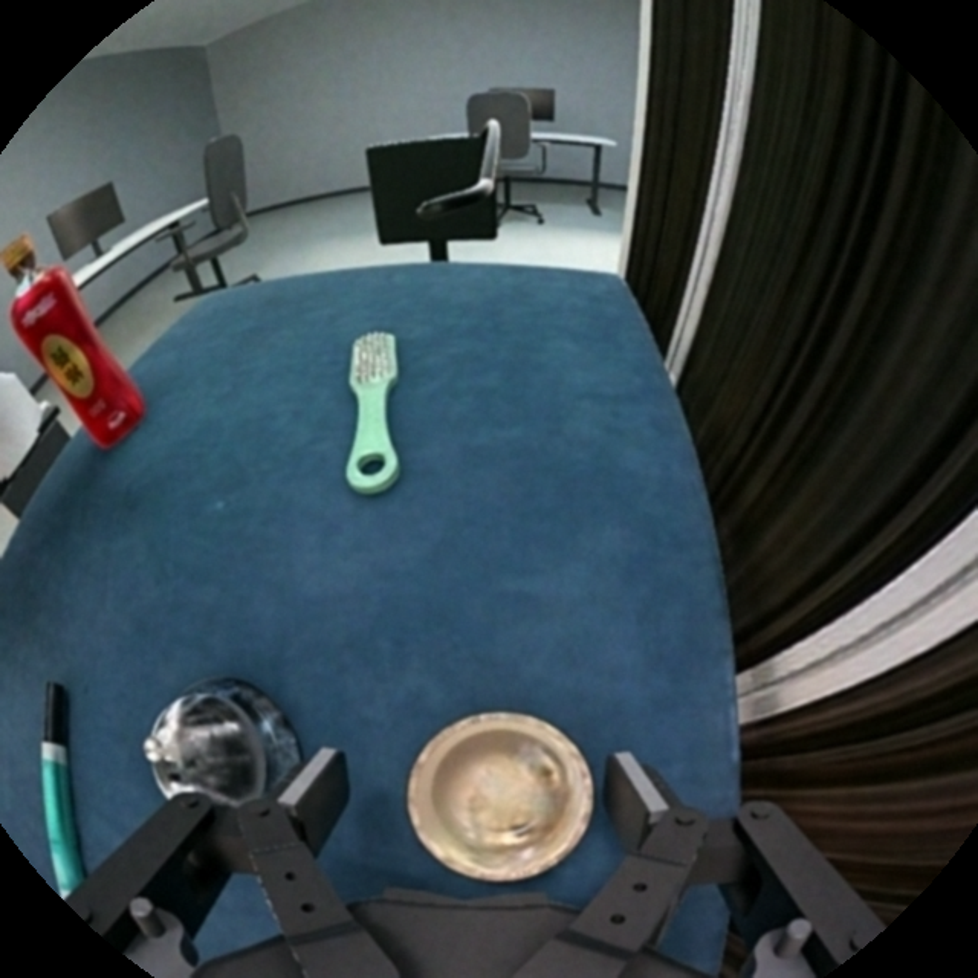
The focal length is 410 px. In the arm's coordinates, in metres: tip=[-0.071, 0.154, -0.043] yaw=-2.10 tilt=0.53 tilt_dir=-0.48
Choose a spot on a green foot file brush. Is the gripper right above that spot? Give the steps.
Green foot file brush: at (382, 376)
Spot straight below the gripper: (478, 772)
Offset right in the image ≈ -0.074 m
Offset up in the image ≈ 0.243 m
Image right, in the arm's axes = (cos(yaw), sin(yaw)) = (cos(-2.10), sin(-2.10)) = (-0.505, -0.863)
Image up, in the arm's axes = (-sin(yaw), cos(yaw)) = (0.863, -0.505)
Move = offset right × image right + offset up × image up = -0.074 × (-0.505, -0.863) + 0.243 × (0.863, -0.505) = (0.247, -0.059) m
Target = tip + move = (-0.071, 0.154) + (0.247, -0.059) = (0.176, 0.095) m
Distance to move = √(0.247² + (-0.059)²) = 0.254 m
Lined up (within 0.02 m)? 0.254 ≥ 0.02, so no
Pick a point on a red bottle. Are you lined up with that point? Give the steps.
Red bottle: at (54, 332)
Spot straight below the gripper: (478, 772)
Offset right in the image ≈ -0.337 m
Offset up in the image ≈ 0.207 m
Image right, in the arm's axes = (cos(yaw), sin(yaw)) = (cos(-2.10), sin(-2.10)) = (-0.505, -0.863)
Image up, in the arm's axes = (-sin(yaw), cos(yaw)) = (0.863, -0.505)
Move = offset right × image right + offset up × image up = -0.337 × (-0.505, -0.863) + 0.207 × (0.863, -0.505) = (0.349, 0.186) m
Target = tip + move = (-0.071, 0.154) + (0.349, 0.186) = (0.278, 0.340) m
Distance to move = √(0.349² + 0.186²) = 0.395 m
Lined up (within 0.02 m)? 0.395 ≥ 0.02, so no
